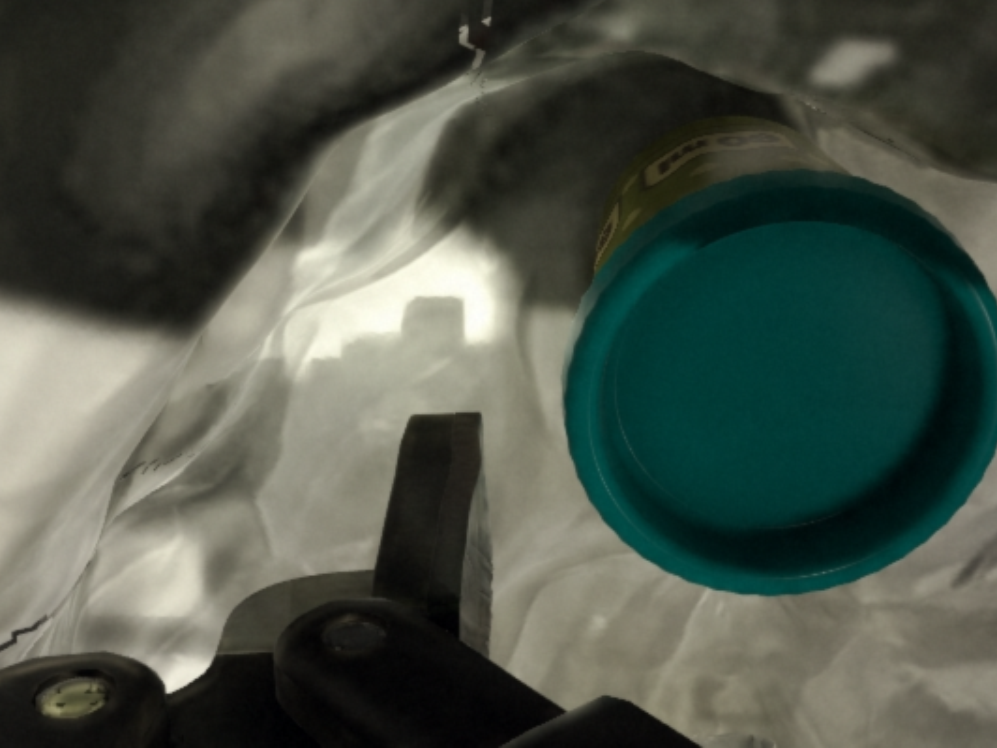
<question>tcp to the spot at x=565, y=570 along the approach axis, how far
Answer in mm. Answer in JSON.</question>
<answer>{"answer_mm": 58}</answer>
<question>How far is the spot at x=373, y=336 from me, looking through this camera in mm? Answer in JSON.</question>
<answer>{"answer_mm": 230}</answer>
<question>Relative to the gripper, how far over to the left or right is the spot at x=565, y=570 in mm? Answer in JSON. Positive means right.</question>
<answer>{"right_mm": -32}</answer>
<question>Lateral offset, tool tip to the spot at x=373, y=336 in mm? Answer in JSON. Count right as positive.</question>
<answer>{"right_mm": -59}</answer>
